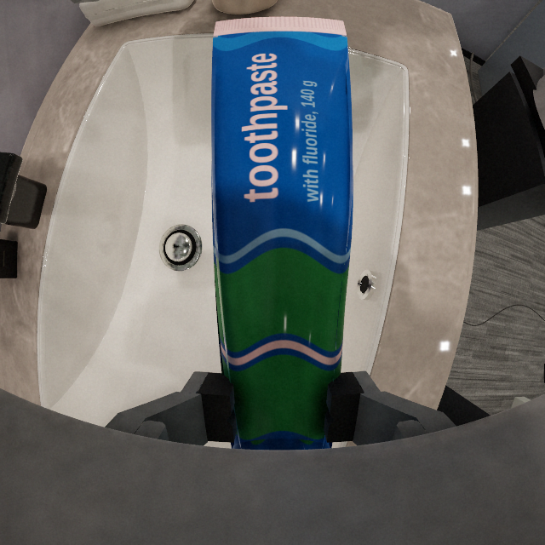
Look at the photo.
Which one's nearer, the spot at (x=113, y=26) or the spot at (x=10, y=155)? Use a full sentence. Of the two, the spot at (x=113, y=26) and the spot at (x=10, y=155), the one nearest the camera is the spot at (x=10, y=155).
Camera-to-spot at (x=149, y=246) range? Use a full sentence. The spot at (x=149, y=246) sits 345 mm from the camera.
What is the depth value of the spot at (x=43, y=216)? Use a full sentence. The spot at (x=43, y=216) appears at a camera distance of 204 mm.
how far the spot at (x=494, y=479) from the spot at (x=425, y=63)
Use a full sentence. The distance separating the spot at (x=494, y=479) and the spot at (x=425, y=63) is roughly 326 mm.
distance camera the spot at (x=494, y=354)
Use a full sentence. The camera sees the spot at (x=494, y=354) at a depth of 952 mm.
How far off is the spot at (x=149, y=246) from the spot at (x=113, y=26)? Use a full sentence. The vector from the spot at (x=113, y=26) to the spot at (x=149, y=246) has a length of 317 mm.
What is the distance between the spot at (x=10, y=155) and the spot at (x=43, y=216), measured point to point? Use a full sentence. The spot at (x=10, y=155) and the spot at (x=43, y=216) sit about 125 mm from each other.
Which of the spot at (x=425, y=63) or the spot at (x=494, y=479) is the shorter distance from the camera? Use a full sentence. In the depth comparison of the spot at (x=425, y=63) and the spot at (x=494, y=479), the closer one is the spot at (x=494, y=479).
